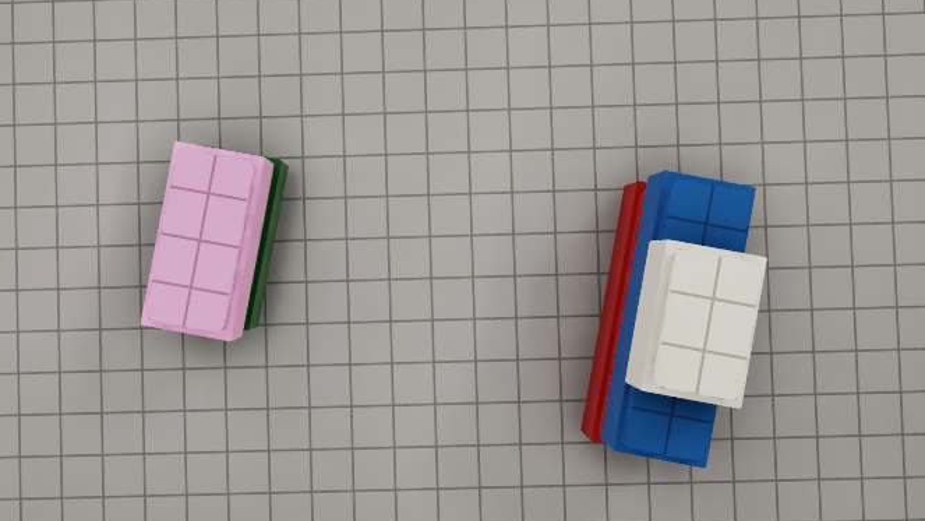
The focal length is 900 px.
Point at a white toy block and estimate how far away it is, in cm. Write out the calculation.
Position in the image: (705, 309)
Opposite edges: (682, 397), (709, 247)
Size in the image = sqrt((709 - 682)^2 + (397 - 247)^2) = 152 px
Physical size ≈ 2.4 cm
Distance from the camera = focal length * physical size / size in the image = 900 * 2.4 / 152 = 14.2 cm
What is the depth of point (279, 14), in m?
0.174
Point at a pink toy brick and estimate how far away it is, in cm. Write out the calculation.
Position in the image: (215, 182)
Opposite edges: (190, 333), (224, 149)
Size in the image = sqrt((224 - 190)^2 + (333 - 149)^2) = 187 px
Physical size ≈ 3.1 cm
Distance from the camera = focal length * physical size / size in the image = 900 * 3.1 / 187 = 14.9 cm
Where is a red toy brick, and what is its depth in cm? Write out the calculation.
Position in the image: (624, 270)
Opposite edges: (592, 441), (633, 183)
Size in the image = sqrt((633 - 592)^2 + (441 - 183)^2) = 261 px
Physical size ≈ 4.7 cm
Distance from the camera = focal length * physical size / size in the image = 900 * 4.7 / 261 = 16.2 cm
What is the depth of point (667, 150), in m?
0.172
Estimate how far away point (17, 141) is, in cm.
17.4
